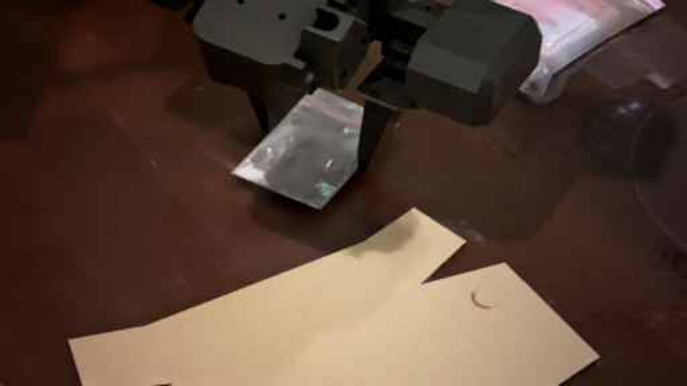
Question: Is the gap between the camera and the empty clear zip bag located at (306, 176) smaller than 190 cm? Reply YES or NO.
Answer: YES

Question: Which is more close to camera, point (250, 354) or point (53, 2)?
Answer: point (250, 354)

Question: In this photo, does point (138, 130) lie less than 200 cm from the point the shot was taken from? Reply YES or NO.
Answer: YES

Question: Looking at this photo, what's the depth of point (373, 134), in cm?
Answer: 95.8

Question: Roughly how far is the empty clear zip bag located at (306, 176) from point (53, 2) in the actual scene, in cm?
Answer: 19.5

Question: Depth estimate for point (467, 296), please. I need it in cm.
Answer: 92.5

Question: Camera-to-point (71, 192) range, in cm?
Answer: 97.2

